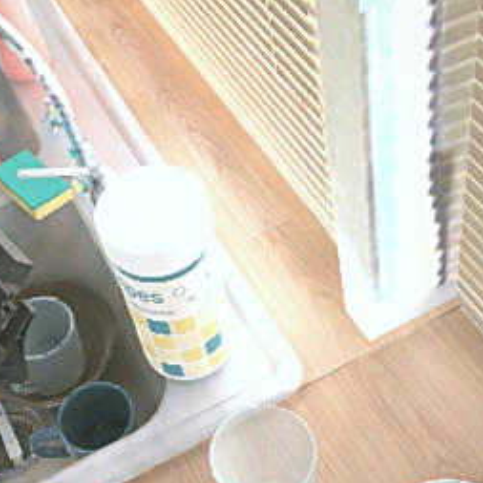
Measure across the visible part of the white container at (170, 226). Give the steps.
Real size: about 9.0 cm
Edge pixels: (122, 290), (216, 255)
Size in the image = sqrt((216 - 122)^2 + (290 - 255)^2) = 100 px
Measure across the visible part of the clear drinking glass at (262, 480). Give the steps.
Real size: about 8.0 cm
Edge pixels: (215, 480), (314, 480)
Size in the image = 314 - 215 = 99 px
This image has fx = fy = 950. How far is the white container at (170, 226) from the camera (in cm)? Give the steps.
Depth = focal length * real size / size in the image = 950 * 9.0 / 100 = 85.5 cm
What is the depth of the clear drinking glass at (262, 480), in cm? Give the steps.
Depth = focal length * real size / size in the image = 950 * 8.0 / 99 = 76.8 cm
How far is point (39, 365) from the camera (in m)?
1.111
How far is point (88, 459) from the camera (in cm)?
90.0
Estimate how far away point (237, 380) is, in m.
0.926
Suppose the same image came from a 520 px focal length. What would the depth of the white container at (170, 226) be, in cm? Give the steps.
Depth = focal length * real size / size in the image = 520 * 9.0 / 100 = 46.8 cm
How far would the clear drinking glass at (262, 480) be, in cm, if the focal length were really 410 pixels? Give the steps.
Depth = focal length * real size / size in the image = 410 * 8.0 / 99 = 33.1 cm
